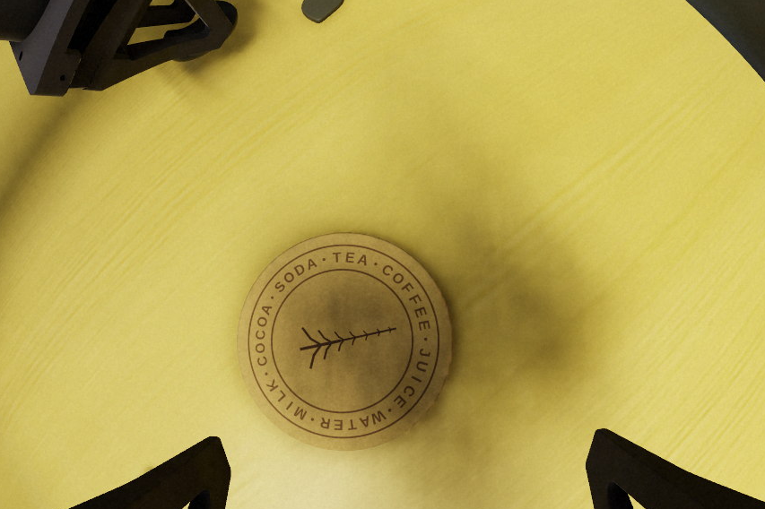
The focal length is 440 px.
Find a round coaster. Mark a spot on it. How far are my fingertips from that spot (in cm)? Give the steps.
Where the fingertips would meet: at (408, 457), depth ~ 10.9 cm
Round coaster: at (384, 344), depth ~ 18.8 cm
Forward = object depth - fingertip depth = 18.8 - 10.9 = 7.9 cm
Right of the fingertips ~ -0.8 cm
Down from the fingertips ~ -2.5 cm
Distance = sqrt(forward**2 + right**2 + down**2) = sqrt(7.9**2 + (-0.8)**2 + (-2.5)**2) = 8.3 cm
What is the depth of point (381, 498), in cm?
18.8
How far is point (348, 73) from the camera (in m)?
0.206
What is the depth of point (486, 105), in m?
0.202
